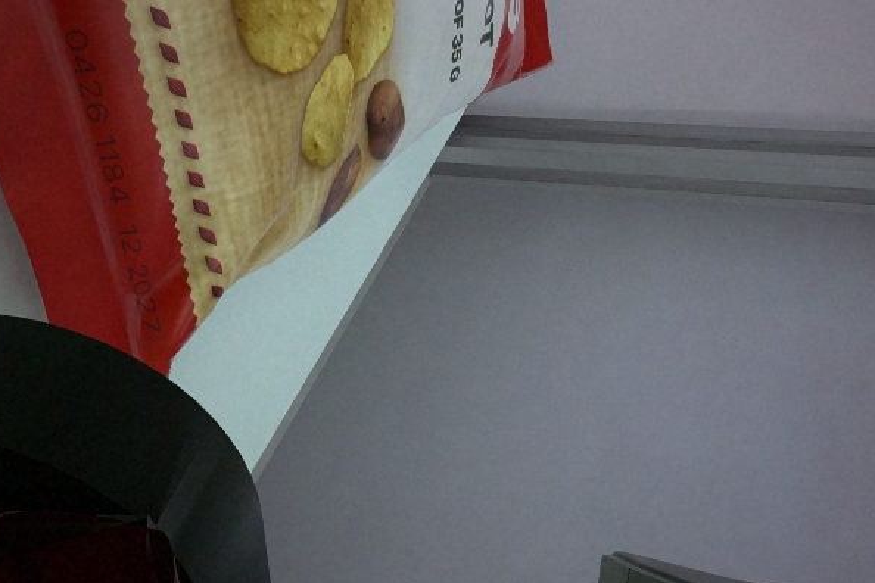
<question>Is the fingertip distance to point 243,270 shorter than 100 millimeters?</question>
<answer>no</answer>
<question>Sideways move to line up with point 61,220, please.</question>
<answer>6.6 centimeters to the left</answer>
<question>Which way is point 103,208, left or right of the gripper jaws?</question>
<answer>left</answer>
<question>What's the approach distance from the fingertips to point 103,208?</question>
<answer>10.4 centimeters</answer>
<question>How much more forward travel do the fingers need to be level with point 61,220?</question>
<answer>9.5 centimeters</answer>
